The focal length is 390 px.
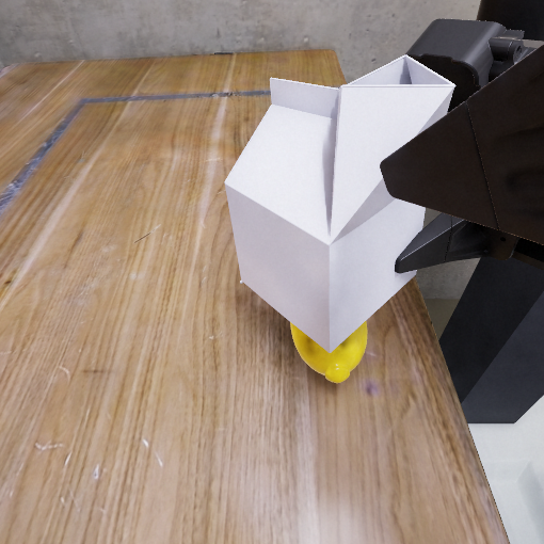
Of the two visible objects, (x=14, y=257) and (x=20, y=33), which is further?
(x=20, y=33)

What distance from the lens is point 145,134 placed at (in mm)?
583

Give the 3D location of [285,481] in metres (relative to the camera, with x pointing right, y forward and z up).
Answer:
(0.008, 0.262, -0.135)

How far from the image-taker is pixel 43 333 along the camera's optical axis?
1.115ft

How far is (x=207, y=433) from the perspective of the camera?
0.282m

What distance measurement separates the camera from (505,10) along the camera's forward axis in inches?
9.34

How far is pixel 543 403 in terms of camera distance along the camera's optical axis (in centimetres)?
90.1

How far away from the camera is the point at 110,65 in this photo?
0.800 metres

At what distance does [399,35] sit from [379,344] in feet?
2.494

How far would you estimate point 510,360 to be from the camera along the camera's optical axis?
0.676m

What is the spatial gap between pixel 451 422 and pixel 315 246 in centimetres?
19.7

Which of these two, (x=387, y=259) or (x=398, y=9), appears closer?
(x=387, y=259)

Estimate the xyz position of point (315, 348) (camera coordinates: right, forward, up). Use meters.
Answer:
(0.030, 0.277, -0.053)

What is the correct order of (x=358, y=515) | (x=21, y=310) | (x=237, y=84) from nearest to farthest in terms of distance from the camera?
(x=358, y=515), (x=21, y=310), (x=237, y=84)

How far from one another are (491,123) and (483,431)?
95.7 centimetres

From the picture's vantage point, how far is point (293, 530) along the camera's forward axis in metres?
0.244

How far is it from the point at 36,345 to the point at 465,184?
1.178ft
